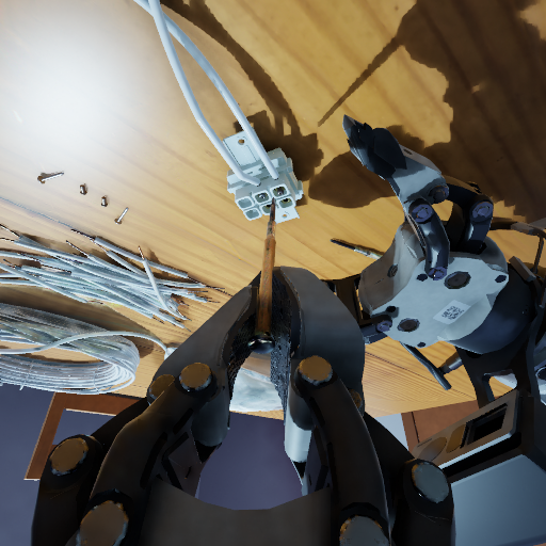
Prompt: How far is the white cable coil at (66, 336) from where the fingertips are? Use cm. Tell me briefly.
Response: approx 32.7cm

Prompt: In the left-right direction, how far is the white wire at (193, 51) from the fingers? Use cm. Tell me briefly.
Response: Close to 3.8cm left.

Prompt: How far forward until the jaws are level with the white wire at (193, 51)? Use cm. Tell me briefly.
Response: Close to 8.1cm.

Prompt: What is the forward (approach-axis) distance from the jaw tips to the white socket module at (243, 158)? Use cm. Tell me briefly.
Response: 10.0cm.

Prompt: You're trying to reach the white socket module at (243, 158). Move left or right? Tell me briefly.
Response: From what I can see, left.

